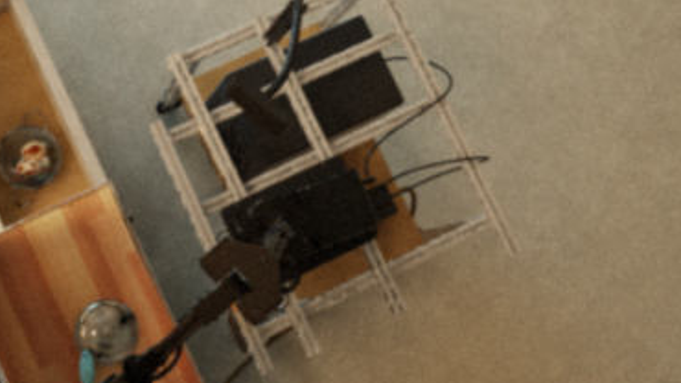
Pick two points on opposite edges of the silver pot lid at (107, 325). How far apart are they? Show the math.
Physical size ≈ 9.0 cm
Opposite edges: (107, 300), (107, 364)
Size in the image = 364 - 300 = 64 px
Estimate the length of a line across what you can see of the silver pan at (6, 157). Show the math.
Physical size ≈ 9.7 cm
Opposite edges: (3, 176), (58, 142)
Size in the image = √((58 - 3)² + (176 - 142)²) = 65 px
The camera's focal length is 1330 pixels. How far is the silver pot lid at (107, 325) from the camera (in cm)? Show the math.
Distance from the camera = focal length × physical size / size in the image = 1330 × 9.0 / 64 = 187.0 cm
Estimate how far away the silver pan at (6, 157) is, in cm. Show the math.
Distance from the camera = focal length × physical size / size in the image = 1330 × 9.7 / 65 = 198.5 cm
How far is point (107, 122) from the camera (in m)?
2.47
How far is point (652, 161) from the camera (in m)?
2.60
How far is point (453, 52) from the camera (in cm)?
258.7
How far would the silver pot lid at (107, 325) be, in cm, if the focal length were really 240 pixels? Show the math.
Distance from the camera = focal length × physical size / size in the image = 240 × 9.0 / 64 = 33.8 cm
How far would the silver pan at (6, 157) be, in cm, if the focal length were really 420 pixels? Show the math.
Distance from the camera = focal length × physical size / size in the image = 420 × 9.7 / 65 = 62.7 cm
